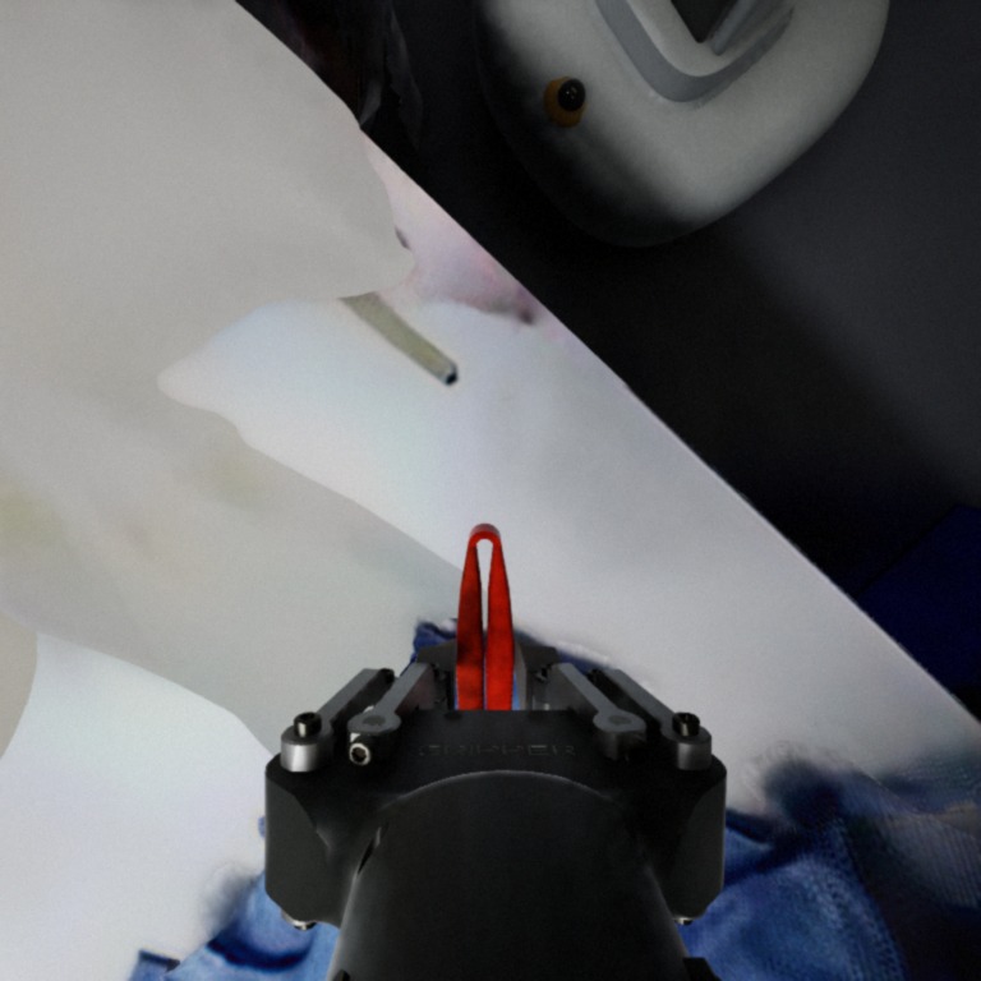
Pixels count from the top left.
[request] What does the arm have to do, in the gripper's frame, to bring its fingertips to the spot at pixel column 32, row 42?
A) 0.183 metres left, 0.245 metres up, 0.009 metres forward B) 0.183 metres right, 0.245 metres down, 0.009 metres forward C) 0.183 metres left, 0.245 metres down, 0.009 metres forward D) 0.183 metres right, 0.245 metres up, 0.009 metres forward
[reply] A
[request] lateral delta fingertips to the spot at pixel column 104, row 446
A) 0.187 metres right B) 0.187 metres left
[reply] B
[request] Which way is the spot at pixel column 59, row 520, left or right of the gripper jaws?
A) left B) right
[reply] A
[request] What is the depth gap between the gripper fingertips and the spot at pixel column 104, row 446, along the approach direction only?
A) 0.052 metres B) 0.100 metres
[reply] A
[request] Give the depth of the spot at pixel column 59, row 520 relative to the camera.
A) 0.494 metres B) 0.156 metres C) 0.278 metres
[reply] C
